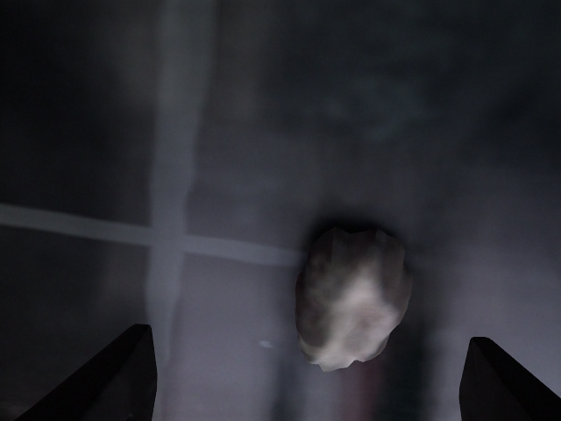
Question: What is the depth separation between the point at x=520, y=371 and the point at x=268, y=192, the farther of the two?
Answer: 3.5 centimetres

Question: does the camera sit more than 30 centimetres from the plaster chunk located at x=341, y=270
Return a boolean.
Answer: false

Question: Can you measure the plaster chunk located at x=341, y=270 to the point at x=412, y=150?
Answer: 3.1 centimetres

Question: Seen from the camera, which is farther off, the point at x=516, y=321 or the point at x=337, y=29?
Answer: the point at x=516, y=321

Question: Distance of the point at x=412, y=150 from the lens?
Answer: 11.4 centimetres

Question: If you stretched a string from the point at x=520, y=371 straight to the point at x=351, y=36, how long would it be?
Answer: 5.5 centimetres

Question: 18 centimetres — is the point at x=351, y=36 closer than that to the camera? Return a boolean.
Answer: true

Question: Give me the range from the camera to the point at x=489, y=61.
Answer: 9.7 centimetres

